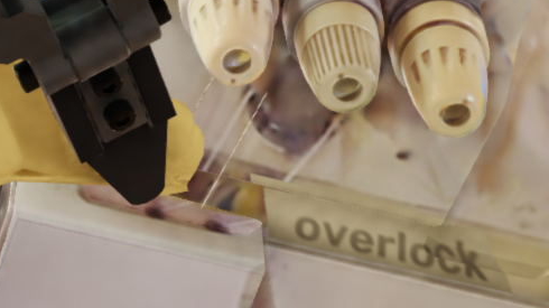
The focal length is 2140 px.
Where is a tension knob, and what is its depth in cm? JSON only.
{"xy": [332, 0], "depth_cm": 54.3}
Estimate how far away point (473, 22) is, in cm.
55.4
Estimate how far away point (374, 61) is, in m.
0.531
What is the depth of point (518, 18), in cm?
57.5
